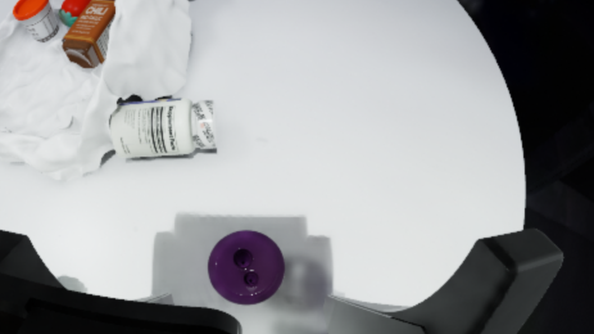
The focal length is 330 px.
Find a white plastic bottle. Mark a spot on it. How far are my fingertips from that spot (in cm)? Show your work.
Where the fingertips would meet: pixel (248, 303), depth ≈ 14.4 cm
White plastic bottle: pixel (137, 123), depth ≈ 24.3 cm
Forward = object depth - fingertip depth = 24.3 - 14.4 = 9.9 cm
Right of the fingertips ≈ -8.6 cm
Down from the fingertips ≈ -8.9 cm
Distance = √(forward² + right² + down²) = √(9.9² + (-8.6)² + (-8.9)²) = 15.8 cm
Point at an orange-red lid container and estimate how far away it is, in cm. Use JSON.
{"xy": [44, 26], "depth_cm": 32.9}
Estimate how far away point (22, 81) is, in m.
0.317
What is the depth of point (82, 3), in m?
0.330
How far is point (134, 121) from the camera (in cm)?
24.4
